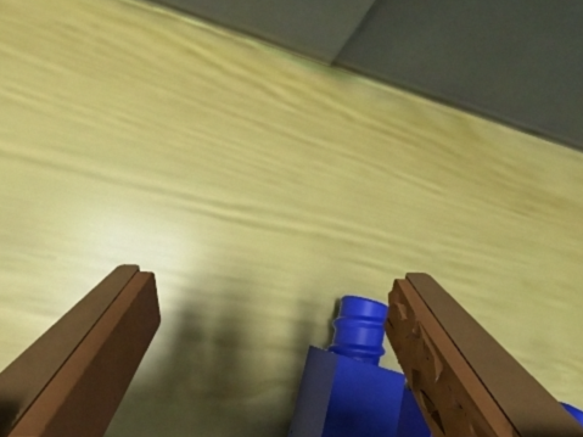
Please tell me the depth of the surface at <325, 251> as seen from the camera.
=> 166 millimetres, roughly.
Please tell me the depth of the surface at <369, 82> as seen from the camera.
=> 201 millimetres, roughly.
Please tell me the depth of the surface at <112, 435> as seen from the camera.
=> 116 millimetres, roughly.
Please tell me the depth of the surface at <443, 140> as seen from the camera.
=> 208 millimetres, roughly.
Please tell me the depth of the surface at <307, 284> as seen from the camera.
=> 159 millimetres, roughly.
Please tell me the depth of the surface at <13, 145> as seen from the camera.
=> 130 millimetres, roughly.
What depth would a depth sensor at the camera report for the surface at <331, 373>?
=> It's roughly 125 millimetres from the lens.
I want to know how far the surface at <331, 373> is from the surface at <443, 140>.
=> I get 151 millimetres.
